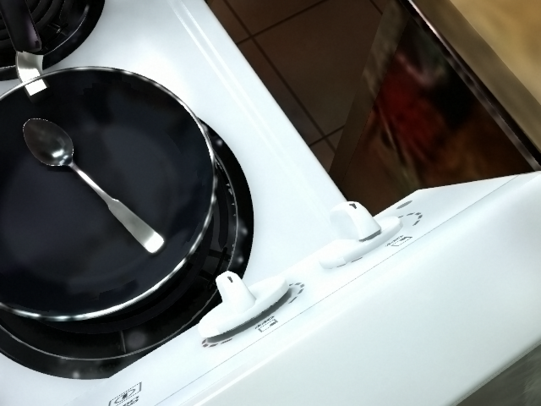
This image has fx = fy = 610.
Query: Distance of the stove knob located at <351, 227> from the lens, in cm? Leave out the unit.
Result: 30.1
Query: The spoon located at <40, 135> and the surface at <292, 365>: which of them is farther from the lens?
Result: spoon located at <40, 135>
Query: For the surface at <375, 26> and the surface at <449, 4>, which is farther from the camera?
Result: surface at <375, 26>
